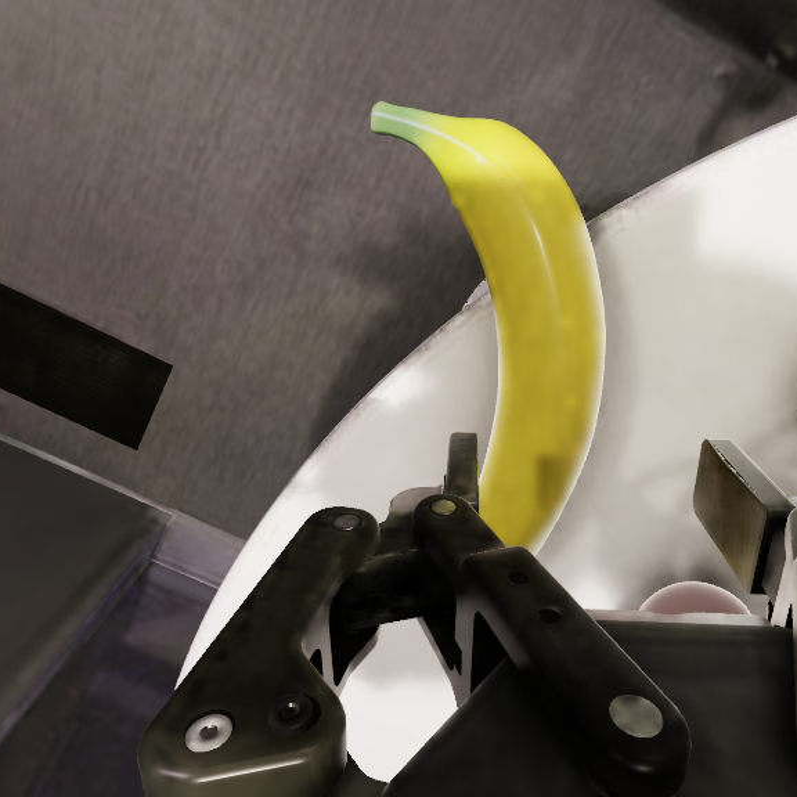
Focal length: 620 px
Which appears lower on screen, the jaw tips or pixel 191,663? pixel 191,663
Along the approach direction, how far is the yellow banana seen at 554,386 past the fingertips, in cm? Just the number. 3.1
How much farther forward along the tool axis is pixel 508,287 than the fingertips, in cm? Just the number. 3.7
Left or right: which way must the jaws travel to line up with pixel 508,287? left
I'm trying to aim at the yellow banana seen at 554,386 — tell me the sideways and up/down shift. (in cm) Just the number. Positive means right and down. -0.4, -1.2
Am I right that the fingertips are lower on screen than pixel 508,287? yes
